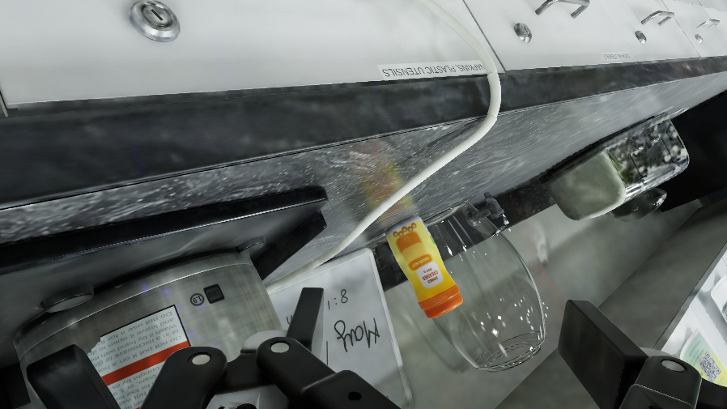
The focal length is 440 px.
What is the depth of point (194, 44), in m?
0.243
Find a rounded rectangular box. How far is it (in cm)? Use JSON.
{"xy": [652, 146], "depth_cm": 113.8}
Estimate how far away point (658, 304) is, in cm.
118.8
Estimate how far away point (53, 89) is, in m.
0.193
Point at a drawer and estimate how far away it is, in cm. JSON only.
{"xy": [635, 18], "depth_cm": 77.3}
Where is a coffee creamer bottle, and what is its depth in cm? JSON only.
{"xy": [423, 259], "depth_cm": 73.6}
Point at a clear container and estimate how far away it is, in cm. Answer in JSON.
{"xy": [503, 325], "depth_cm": 87.4}
